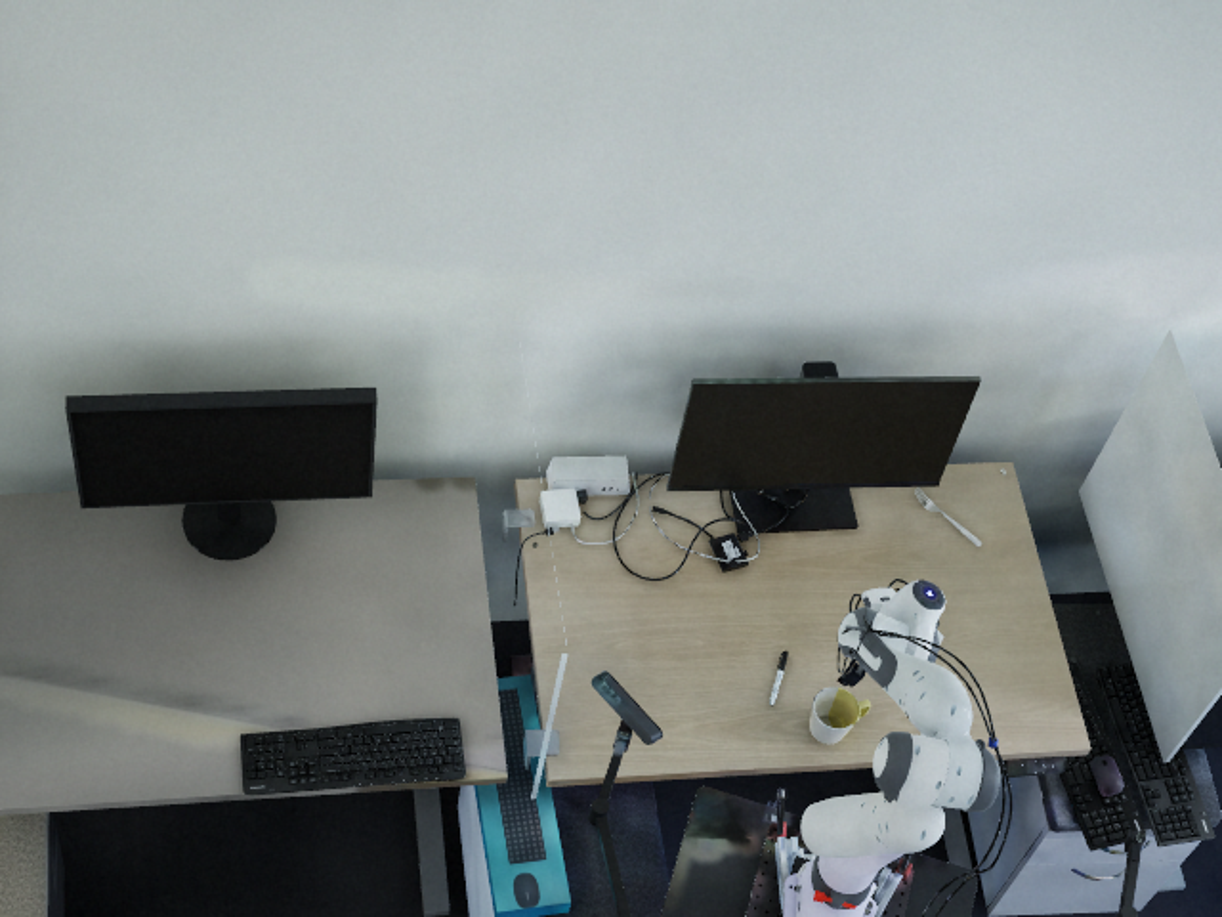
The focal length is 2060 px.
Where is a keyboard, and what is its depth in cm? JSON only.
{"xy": [398, 747], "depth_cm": 418.3}
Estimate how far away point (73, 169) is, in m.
3.727
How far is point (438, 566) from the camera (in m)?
4.453
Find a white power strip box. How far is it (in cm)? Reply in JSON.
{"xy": [583, 470], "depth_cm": 459.5}
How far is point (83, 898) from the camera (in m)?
4.741
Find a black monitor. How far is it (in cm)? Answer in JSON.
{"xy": [804, 438], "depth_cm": 440.9}
